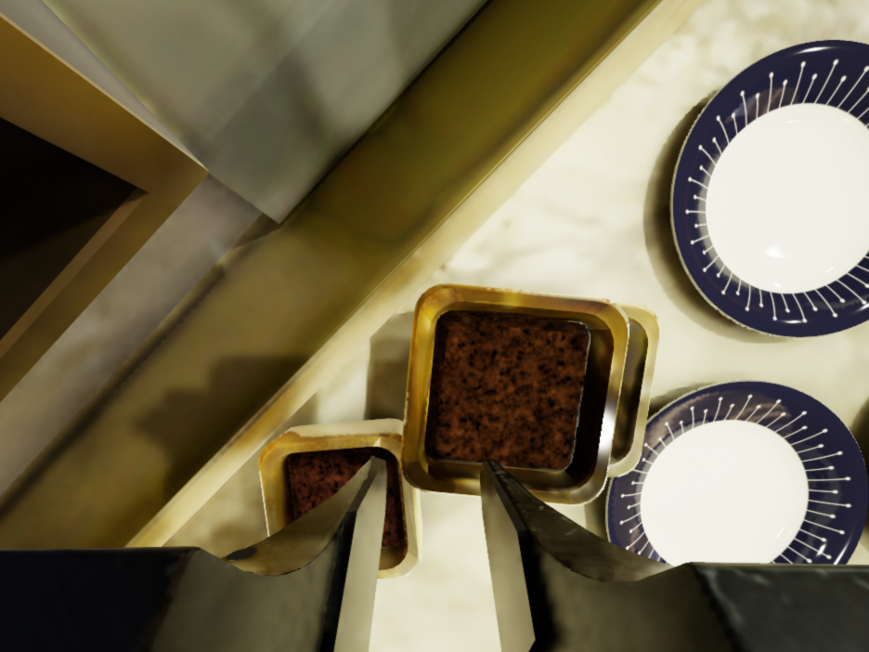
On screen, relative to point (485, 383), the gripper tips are lower.
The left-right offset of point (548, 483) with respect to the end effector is 5 centimeters to the right.
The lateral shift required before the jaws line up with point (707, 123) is 15 centimeters to the right.
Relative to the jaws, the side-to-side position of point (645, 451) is 13 centimeters to the right.
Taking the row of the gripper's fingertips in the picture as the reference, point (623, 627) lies below it.
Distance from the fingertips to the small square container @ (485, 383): 5 centimeters.
